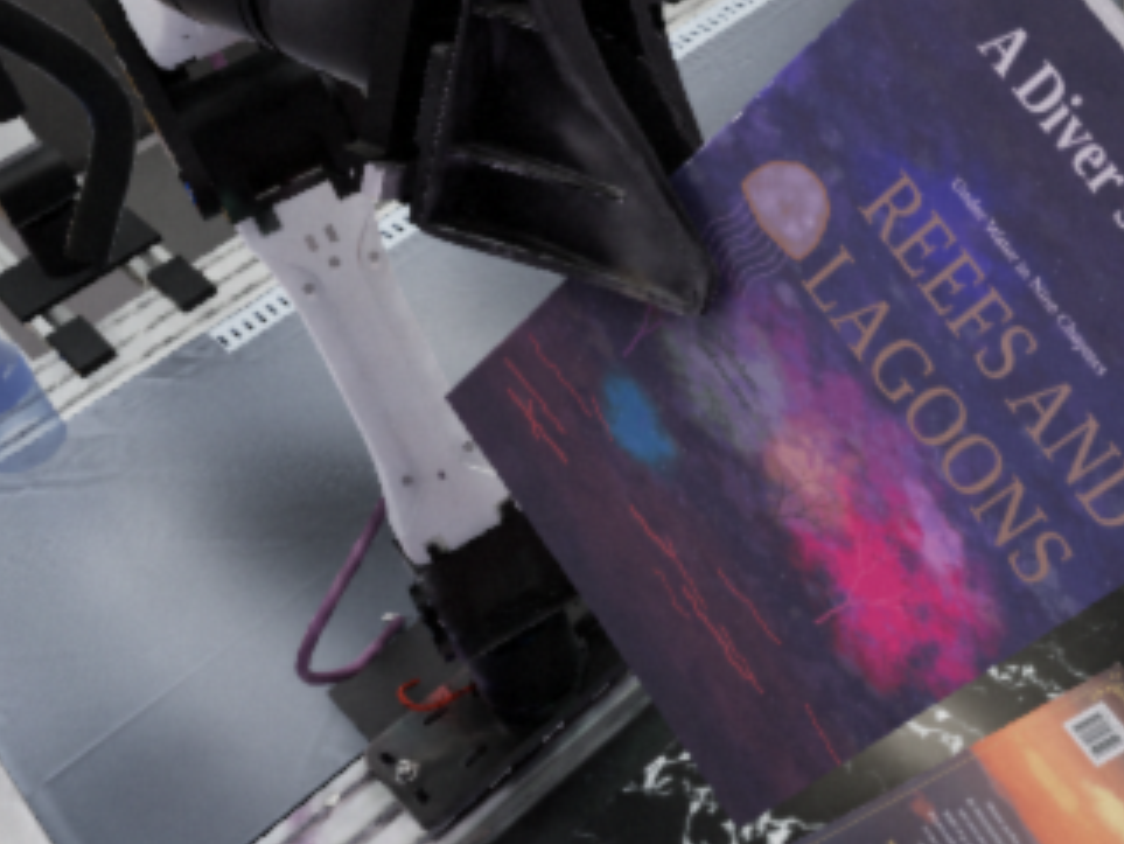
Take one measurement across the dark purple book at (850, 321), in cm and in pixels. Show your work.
Real size ≈ 14.9 cm
Edge pixels: (706, 144), (1084, 608)
Apparent size = √((1084 − 706)² + (608 − 144)²) = 598 px
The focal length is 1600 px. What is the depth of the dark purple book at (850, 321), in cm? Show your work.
Distance = focal length × real size / apparent size = 1600 × 14.9 / 598 = 39.9 cm
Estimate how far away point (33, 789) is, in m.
0.940
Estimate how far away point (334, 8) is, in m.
0.440
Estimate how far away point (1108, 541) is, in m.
0.380
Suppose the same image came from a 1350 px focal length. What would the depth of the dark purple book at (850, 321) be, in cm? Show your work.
Distance = focal length × real size / apparent size = 1350 × 14.9 / 598 = 33.6 cm
